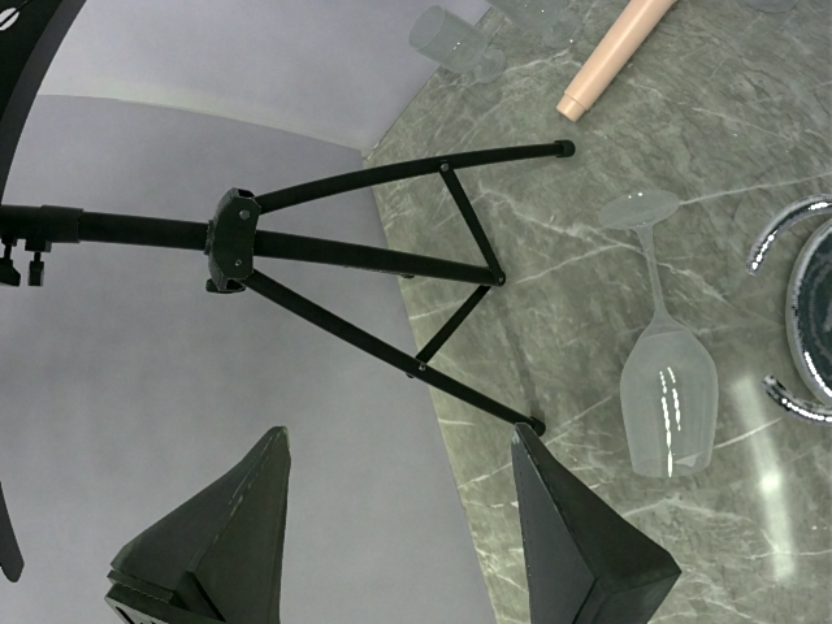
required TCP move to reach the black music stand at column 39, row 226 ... 0.217 m left, 0.104 m up and 0.030 m forward.
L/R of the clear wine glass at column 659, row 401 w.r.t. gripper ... Right.
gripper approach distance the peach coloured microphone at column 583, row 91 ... 0.220 m.
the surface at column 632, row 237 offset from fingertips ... 0.196 m right, 0.080 m up and 0.178 m forward.
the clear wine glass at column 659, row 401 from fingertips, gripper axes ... 0.161 m right, 0.016 m down and 0.062 m forward.
